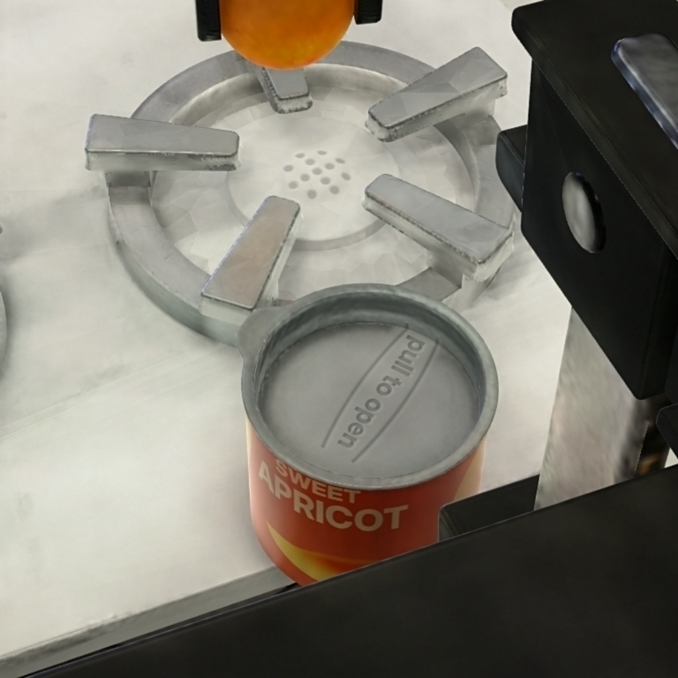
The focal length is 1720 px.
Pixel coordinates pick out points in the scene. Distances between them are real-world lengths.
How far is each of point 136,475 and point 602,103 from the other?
1.138 ft

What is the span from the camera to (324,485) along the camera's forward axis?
423 mm

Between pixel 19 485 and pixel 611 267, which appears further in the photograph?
pixel 19 485

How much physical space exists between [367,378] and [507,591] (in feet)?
0.915

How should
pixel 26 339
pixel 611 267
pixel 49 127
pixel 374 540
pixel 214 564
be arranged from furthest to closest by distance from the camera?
pixel 49 127
pixel 26 339
pixel 214 564
pixel 374 540
pixel 611 267

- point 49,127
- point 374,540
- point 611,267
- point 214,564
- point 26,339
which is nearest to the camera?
point 611,267

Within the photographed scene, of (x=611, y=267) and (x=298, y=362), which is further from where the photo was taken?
(x=298, y=362)

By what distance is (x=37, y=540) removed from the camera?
1.555 feet

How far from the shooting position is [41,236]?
0.545 metres

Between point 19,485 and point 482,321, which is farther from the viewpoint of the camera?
point 482,321

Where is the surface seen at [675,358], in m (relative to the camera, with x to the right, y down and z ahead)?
(0.032, 0.002, 0.163)

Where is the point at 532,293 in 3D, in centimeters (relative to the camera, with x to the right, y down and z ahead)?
(6.0, -1.4, 53.2)

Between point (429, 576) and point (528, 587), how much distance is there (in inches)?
0.40

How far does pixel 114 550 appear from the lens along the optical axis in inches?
18.60

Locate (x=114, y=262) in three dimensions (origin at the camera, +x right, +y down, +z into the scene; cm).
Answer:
(-7.0, -2.4, 53.9)

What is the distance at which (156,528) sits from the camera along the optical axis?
1.565 ft

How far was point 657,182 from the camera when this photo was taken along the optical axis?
5.90 inches

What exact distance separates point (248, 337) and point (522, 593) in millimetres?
275

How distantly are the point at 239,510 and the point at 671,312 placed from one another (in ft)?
1.090

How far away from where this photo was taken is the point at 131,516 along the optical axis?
1.573ft

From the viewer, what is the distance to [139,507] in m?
0.481

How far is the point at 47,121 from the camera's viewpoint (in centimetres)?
57.8

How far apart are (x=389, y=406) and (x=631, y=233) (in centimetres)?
29.3
